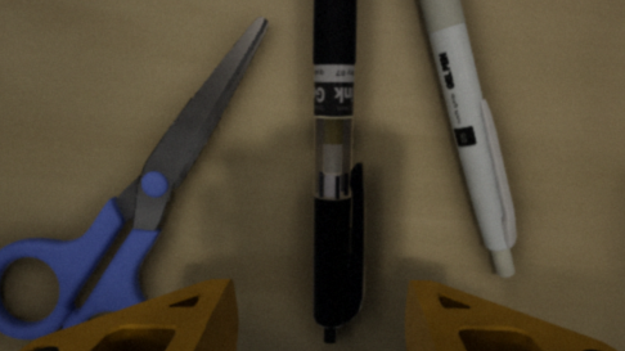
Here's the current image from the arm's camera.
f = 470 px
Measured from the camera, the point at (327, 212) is 0.141 meters away.
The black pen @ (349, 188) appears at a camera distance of 0.142 meters.
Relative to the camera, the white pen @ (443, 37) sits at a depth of 0.131 meters.
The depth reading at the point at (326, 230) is 0.143 meters.
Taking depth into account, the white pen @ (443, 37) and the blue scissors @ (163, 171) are 0.094 meters apart.
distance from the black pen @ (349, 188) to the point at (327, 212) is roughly 0.010 meters
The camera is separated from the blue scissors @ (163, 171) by 0.149 meters.
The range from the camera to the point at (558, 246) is 0.152 meters.
